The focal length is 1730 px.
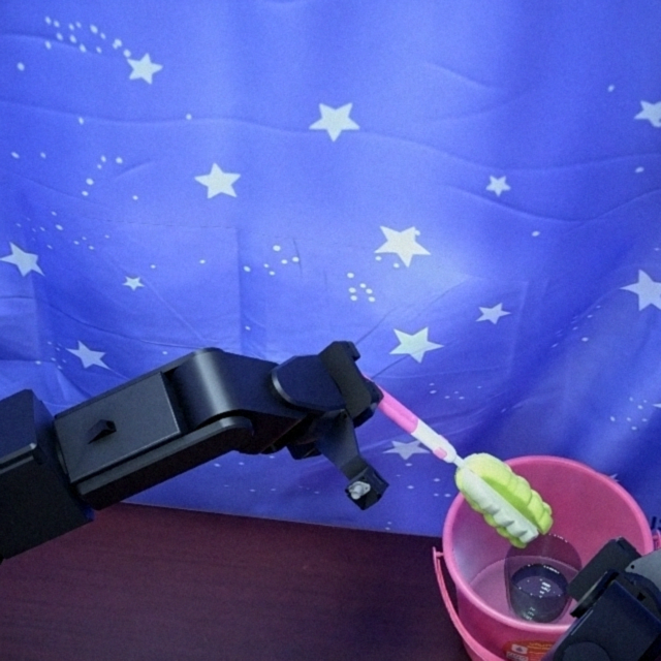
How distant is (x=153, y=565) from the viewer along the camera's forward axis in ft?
6.315

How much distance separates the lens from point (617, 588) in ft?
4.858

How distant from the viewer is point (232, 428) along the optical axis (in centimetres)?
138.2

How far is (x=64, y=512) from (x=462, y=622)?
567mm

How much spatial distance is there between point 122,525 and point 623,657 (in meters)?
0.701

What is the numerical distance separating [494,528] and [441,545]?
10.4 centimetres

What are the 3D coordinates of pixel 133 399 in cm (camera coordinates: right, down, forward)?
(-16.0, 5.6, 140.3)

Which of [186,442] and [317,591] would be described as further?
[317,591]

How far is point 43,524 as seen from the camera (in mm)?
1401

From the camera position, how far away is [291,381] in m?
1.443

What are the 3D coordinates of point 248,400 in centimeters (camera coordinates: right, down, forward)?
(-6.6, 5.6, 139.9)

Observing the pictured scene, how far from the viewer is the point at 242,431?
1392mm

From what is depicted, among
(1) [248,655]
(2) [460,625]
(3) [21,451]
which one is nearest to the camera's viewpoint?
(3) [21,451]

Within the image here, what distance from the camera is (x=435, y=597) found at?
1.897 meters

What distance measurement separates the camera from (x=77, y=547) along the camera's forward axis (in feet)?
6.364

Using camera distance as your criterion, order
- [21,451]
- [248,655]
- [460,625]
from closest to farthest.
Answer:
1. [21,451]
2. [460,625]
3. [248,655]

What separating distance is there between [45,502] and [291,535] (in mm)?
598

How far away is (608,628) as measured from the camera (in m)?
1.460

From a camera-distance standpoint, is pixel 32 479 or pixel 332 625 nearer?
pixel 32 479

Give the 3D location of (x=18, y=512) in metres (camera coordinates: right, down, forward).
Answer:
(-0.251, 0.147, 1.389)

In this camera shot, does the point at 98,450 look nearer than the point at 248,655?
Yes

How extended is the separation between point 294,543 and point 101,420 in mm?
595

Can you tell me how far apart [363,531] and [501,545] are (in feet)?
0.542
